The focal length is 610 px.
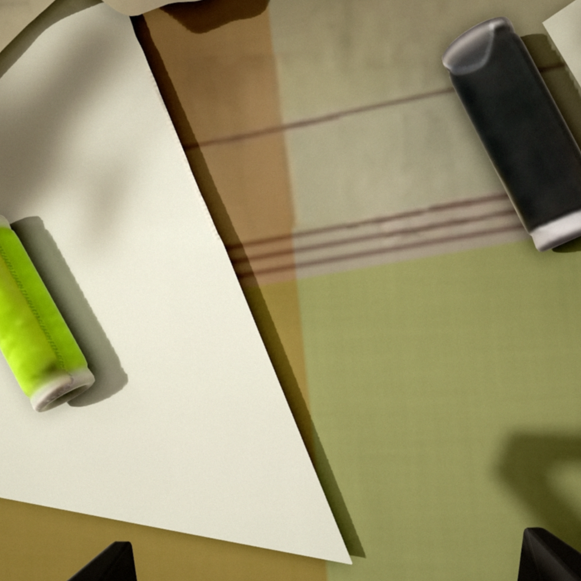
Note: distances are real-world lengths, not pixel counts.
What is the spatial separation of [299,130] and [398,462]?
4.35 inches

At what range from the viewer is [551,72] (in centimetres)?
18.6

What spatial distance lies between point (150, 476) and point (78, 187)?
100 millimetres

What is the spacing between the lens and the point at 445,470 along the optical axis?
18.8 centimetres

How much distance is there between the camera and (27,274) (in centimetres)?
19.7

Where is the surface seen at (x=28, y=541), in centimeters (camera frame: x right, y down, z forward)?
(-9.1, 8.7, 21.2)

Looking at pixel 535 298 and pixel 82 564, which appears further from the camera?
pixel 82 564

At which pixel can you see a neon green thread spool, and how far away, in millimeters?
(34,336), 190 millimeters

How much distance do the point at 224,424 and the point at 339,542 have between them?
50mm

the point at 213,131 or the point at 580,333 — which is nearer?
the point at 580,333

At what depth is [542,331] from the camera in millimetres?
184

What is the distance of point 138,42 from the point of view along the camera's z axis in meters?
0.205

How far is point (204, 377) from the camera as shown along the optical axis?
0.197 meters

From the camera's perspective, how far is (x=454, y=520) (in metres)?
0.187

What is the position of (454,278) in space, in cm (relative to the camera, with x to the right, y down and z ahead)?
(5.1, -0.4, 18.9)

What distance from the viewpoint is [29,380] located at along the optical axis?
0.188 metres

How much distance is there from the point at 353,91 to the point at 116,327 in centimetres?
11.0

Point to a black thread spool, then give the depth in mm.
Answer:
(555, 199), 164 mm
